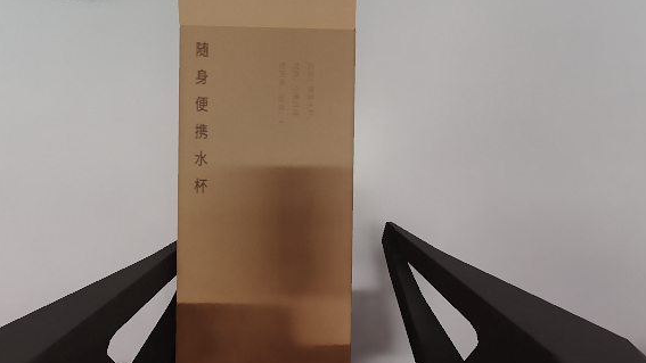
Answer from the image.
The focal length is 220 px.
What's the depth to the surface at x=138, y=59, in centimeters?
13.0 centimeters
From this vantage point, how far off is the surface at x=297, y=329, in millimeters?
78 millimeters
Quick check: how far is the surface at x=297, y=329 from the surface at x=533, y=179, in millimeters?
173 millimeters
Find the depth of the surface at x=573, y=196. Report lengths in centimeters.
16.0 centimeters
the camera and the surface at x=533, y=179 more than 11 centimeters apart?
Yes
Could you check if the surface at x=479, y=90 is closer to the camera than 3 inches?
No
